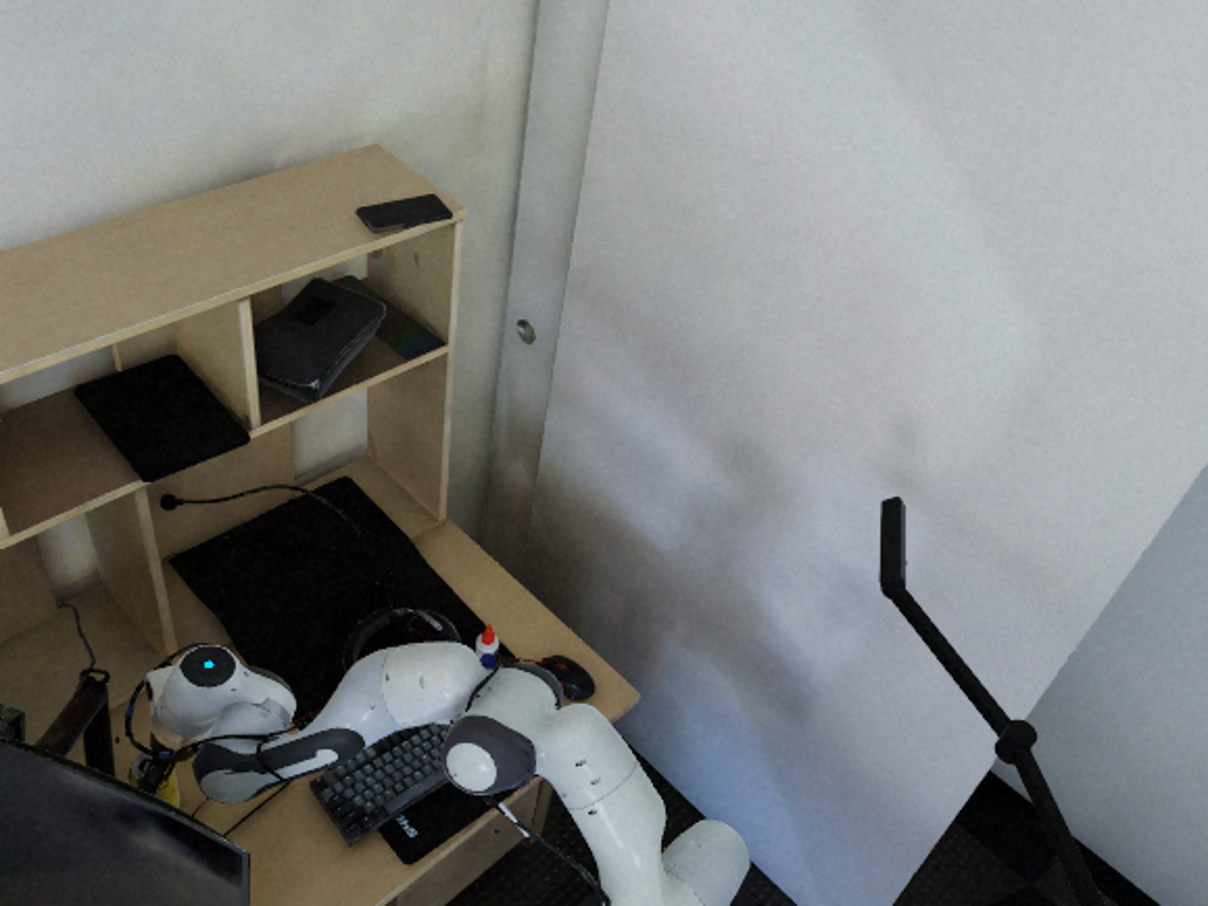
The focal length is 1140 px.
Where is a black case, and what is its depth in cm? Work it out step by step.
Position in the image: (318, 326)
Opposite edges: (267, 385), (350, 290)
Size in the image = √((350 − 267)² + (385 − 290)²) = 126 px
Actual size ≈ 21.5 cm
Depth = focal length × actual size ÷ size in the image = 1140 × 21.5 ÷ 126 = 194.5 cm
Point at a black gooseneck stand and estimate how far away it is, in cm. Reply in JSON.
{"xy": [361, 600], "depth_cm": 220.5}
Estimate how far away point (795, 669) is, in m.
2.370
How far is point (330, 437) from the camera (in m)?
2.440
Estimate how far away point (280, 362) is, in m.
1.833
